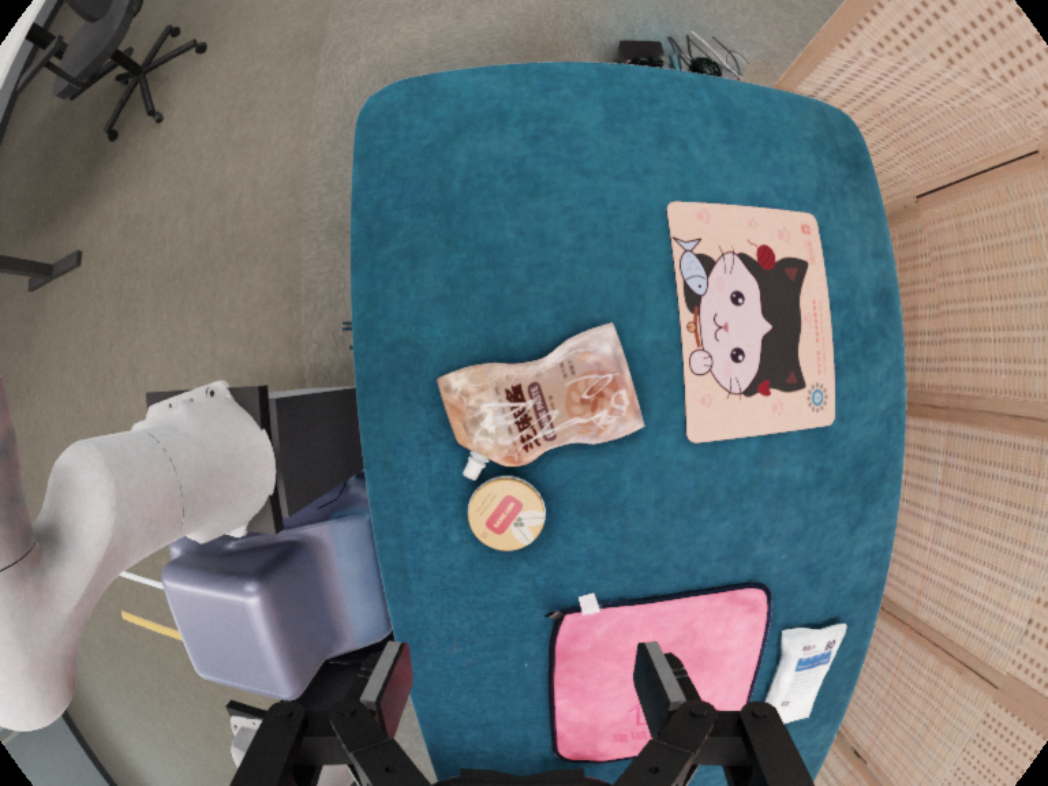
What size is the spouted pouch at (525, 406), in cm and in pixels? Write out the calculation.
Physical span: about 17.9 cm
Opposite edges: (453, 429), (630, 375)
Span in the image = sqrt((630 - 453)^2 + (429 - 375)^2) = 185 px
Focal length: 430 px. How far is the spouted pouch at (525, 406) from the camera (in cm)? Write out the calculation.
Depth = focal length * physical span / span in the image = 430 * 17.9 / 185 = 41.6 cm
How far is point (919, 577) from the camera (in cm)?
59.2
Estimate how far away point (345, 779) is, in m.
0.424
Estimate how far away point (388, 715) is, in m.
0.106
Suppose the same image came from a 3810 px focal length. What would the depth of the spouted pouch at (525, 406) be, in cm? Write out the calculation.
Depth = focal length * physical span / span in the image = 3810 * 17.9 / 185 = 368.6 cm
